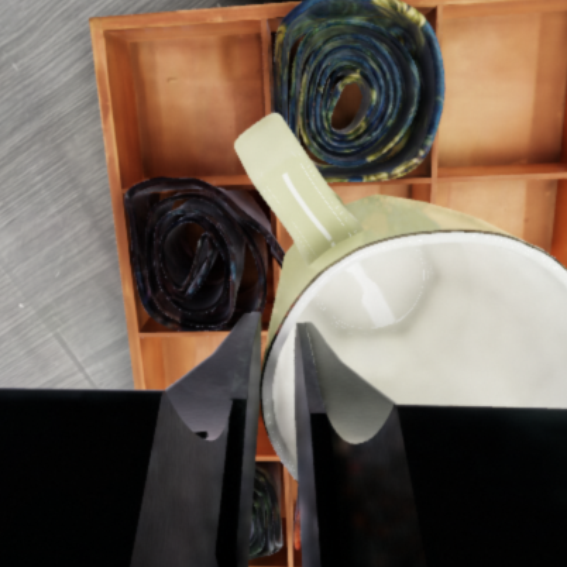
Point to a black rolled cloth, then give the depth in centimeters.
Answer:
(155, 243), 28.7 centimeters

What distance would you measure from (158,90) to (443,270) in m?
0.20

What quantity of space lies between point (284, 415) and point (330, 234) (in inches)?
2.00

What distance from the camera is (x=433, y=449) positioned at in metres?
0.04

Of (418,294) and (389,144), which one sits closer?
(418,294)

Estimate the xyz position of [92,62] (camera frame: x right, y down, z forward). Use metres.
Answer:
(-0.116, -0.134, 0.308)

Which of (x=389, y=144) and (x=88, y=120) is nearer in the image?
(x=389, y=144)

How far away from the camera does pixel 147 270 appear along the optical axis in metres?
0.30

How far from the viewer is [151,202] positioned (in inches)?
12.15

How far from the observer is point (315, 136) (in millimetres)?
277

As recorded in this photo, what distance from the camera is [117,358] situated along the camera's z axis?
0.37m

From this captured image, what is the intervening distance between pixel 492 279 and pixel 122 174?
0.644ft

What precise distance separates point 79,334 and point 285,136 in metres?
0.28

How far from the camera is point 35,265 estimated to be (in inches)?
13.74

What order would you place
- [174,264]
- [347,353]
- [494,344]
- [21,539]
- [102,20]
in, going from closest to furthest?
[21,539] < [494,344] < [347,353] < [102,20] < [174,264]

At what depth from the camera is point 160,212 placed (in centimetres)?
29.9

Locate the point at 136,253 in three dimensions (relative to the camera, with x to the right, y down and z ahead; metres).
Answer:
(-0.083, -0.017, 0.294)

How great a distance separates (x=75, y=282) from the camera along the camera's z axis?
35.2 centimetres
